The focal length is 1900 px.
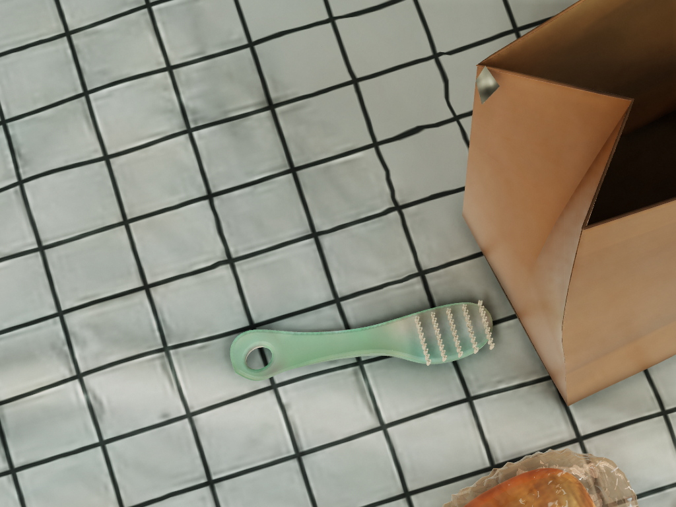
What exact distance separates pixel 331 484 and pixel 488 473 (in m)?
0.084

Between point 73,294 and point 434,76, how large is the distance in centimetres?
23.5

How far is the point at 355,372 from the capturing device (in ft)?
3.364

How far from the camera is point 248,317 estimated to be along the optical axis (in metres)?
1.038

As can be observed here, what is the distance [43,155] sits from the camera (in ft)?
3.455

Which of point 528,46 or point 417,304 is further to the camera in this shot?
point 417,304

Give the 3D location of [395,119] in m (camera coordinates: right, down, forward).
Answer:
(0.032, -0.075, 1.063)

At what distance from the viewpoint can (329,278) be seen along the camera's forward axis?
41.03 inches

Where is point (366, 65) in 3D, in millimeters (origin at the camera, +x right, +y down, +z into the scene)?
(16, -106, 1070)

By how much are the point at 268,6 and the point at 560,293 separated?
0.277m

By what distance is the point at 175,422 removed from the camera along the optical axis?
1023 millimetres

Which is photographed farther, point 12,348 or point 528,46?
point 12,348

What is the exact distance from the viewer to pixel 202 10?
42.34 inches

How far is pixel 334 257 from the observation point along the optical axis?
41.12 inches

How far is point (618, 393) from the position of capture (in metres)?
1.022

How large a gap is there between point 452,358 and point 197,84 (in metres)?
0.212
